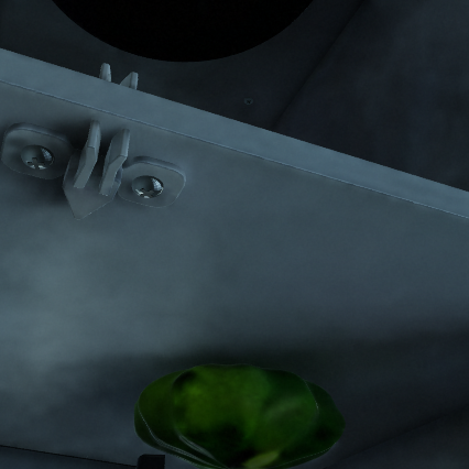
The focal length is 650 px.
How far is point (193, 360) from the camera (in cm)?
24.0
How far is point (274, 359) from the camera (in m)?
0.235
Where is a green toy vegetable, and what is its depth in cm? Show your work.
Location: (242, 408)
Endpoints: (134, 416), (343, 416)
Size in the image = 343 - 134 = 209 px
True size ~ 7.4 cm
Depth = focal length * true size / size in the image = 650 * 7.4 / 209 = 23.0 cm
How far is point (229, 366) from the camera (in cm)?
22.8
